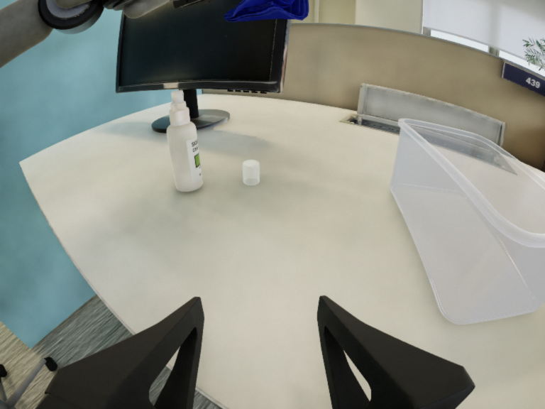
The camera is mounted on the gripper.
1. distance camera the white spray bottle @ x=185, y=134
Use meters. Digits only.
0.263
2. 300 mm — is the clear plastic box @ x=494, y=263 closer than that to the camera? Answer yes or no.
yes
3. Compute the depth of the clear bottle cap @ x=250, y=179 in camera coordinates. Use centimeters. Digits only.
31.1
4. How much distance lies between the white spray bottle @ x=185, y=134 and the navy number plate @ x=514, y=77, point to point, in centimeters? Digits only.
86.4
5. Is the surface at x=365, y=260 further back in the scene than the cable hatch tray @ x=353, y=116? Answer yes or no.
no
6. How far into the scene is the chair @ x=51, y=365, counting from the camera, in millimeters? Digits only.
570
